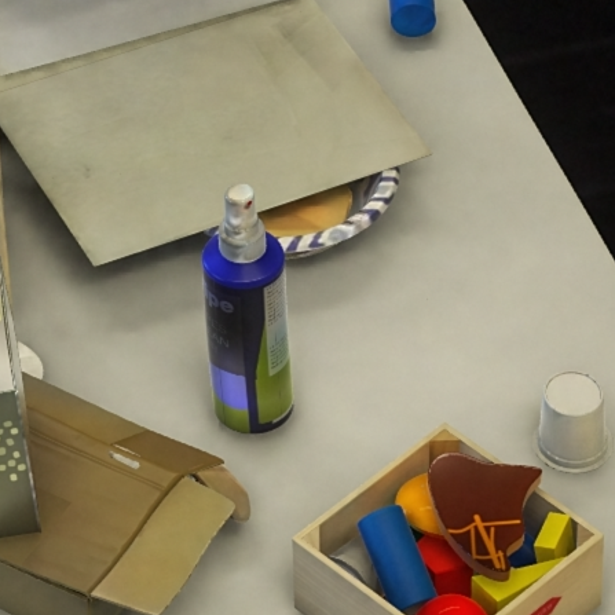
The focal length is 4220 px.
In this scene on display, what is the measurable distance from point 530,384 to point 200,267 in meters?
0.236

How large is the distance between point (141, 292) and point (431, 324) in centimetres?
18.9

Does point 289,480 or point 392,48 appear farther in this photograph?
point 392,48

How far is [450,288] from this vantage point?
2714 mm

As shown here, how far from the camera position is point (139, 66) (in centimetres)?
281.2

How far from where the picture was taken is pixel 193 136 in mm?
2761

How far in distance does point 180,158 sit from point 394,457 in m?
0.270

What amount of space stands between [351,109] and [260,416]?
264 mm

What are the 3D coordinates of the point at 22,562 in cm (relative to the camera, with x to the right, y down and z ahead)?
(-16.8, 15.0, 248.5)

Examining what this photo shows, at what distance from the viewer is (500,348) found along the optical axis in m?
2.675

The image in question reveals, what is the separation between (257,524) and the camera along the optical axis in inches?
101.26

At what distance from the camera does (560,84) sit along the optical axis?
396.9 centimetres

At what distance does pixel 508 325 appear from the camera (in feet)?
8.824

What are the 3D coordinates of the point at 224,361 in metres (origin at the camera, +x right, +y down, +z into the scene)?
(-0.051, 0.033, 2.581)

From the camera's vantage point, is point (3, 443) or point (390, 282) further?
point (390, 282)

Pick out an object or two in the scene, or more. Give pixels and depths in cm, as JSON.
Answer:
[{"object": "brown cardboard box", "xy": [84, 552], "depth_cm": 248.9}, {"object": "small wooden box", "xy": [534, 614], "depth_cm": 246.3}]

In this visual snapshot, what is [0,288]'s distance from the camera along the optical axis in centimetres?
250.0
